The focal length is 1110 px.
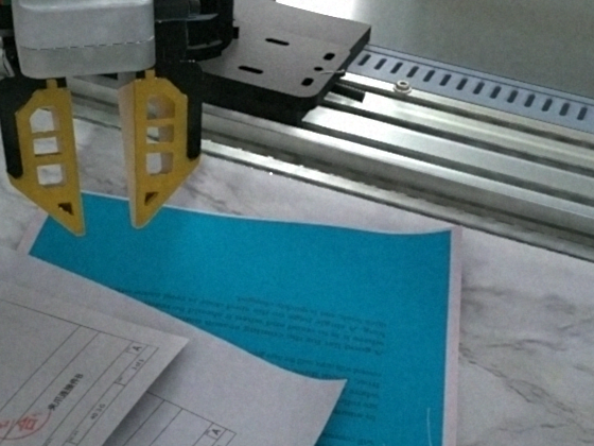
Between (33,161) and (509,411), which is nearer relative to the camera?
(33,161)

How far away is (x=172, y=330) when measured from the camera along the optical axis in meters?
0.486

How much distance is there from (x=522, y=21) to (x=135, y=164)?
43.5cm

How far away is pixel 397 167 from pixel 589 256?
0.377 feet

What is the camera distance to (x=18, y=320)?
1.591 ft

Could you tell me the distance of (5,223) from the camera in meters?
0.549

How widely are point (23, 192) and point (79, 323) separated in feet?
0.283

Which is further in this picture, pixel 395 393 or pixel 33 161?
pixel 395 393

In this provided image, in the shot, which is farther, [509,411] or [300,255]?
[300,255]

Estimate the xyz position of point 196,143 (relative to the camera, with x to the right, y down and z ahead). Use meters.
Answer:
(-0.039, -0.031, 0.429)

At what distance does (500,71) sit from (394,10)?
10.5 cm

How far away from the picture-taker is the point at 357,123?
65.3cm

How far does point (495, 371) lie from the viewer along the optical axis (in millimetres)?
487

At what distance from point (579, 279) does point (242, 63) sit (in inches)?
9.39

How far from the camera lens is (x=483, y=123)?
0.663 metres

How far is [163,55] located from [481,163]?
0.267m

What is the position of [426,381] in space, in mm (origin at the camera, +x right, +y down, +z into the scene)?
(56, 68, 477)

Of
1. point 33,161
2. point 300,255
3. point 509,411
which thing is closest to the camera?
point 33,161

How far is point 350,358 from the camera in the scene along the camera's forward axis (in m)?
0.484

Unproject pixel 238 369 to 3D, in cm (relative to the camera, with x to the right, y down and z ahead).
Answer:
(-2.5, 6.2, 47.1)

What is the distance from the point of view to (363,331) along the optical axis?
49.9cm

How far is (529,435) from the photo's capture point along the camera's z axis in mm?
457

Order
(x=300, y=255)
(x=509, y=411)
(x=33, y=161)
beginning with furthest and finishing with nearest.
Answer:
1. (x=300, y=255)
2. (x=509, y=411)
3. (x=33, y=161)
